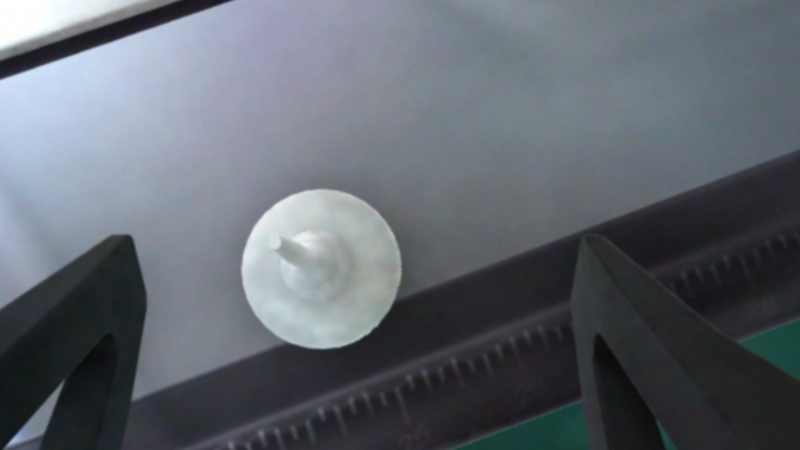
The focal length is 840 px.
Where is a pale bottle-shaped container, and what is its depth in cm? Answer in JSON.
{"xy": [280, 304], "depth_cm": 12.3}
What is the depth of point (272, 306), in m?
0.12
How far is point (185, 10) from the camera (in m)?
0.18
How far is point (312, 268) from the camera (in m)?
0.11
